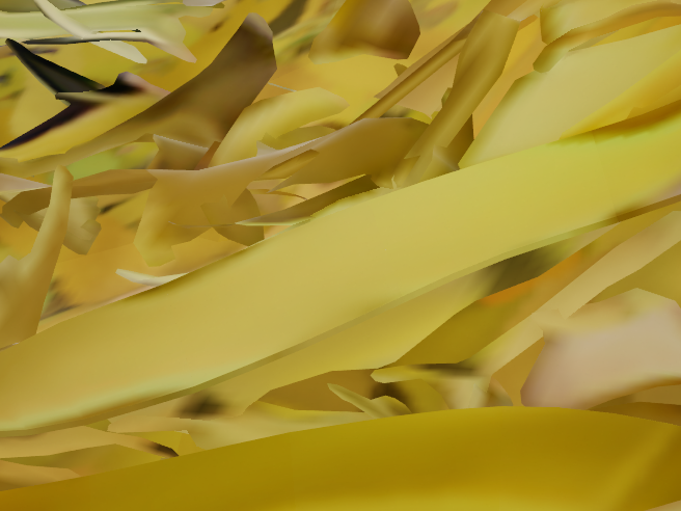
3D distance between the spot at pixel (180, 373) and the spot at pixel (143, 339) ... 1.3 centimetres.
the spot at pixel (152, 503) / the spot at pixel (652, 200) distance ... 11.9 centimetres.
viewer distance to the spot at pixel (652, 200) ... 52.4 centimetres.
